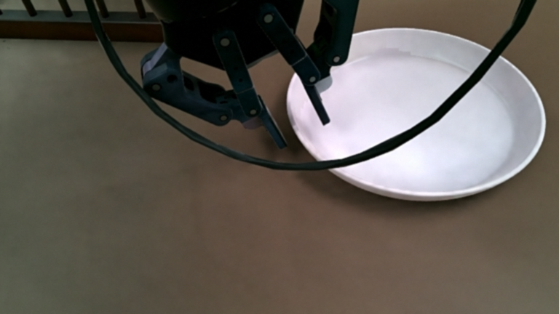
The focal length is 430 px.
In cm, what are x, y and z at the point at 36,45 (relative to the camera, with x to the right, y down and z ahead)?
(-24.8, -11.4, 44.3)

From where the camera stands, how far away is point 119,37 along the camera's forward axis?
0.43 metres

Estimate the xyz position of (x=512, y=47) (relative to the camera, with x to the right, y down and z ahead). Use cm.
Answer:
(21.0, -9.9, 39.2)

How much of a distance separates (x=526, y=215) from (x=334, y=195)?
4.80 inches

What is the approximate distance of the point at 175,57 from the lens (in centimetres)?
24.0

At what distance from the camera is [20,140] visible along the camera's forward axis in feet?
1.15

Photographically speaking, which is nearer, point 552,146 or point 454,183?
point 454,183

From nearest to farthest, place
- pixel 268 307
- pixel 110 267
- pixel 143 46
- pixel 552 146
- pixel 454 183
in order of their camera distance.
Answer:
pixel 268 307 < pixel 110 267 < pixel 454 183 < pixel 552 146 < pixel 143 46

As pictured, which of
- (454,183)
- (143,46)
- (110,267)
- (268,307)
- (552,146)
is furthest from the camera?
(143,46)

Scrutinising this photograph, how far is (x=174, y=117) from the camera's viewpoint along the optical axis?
0.36 meters

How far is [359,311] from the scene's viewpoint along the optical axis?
0.24 metres

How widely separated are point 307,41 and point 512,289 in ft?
0.91

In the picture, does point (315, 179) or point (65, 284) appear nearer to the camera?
point (65, 284)

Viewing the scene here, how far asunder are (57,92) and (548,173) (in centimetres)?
40.0

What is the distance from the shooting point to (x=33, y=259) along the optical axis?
0.907 ft

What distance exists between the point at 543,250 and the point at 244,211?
0.18m

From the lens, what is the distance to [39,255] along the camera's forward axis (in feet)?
0.91

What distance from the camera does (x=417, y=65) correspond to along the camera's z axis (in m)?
0.38

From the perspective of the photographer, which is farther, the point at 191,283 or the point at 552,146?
the point at 552,146

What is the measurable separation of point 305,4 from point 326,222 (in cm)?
27.5

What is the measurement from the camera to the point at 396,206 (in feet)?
0.94

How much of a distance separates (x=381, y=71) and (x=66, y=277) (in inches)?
11.23

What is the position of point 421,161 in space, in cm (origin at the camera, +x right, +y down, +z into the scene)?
(10.0, 0.3, 30.5)
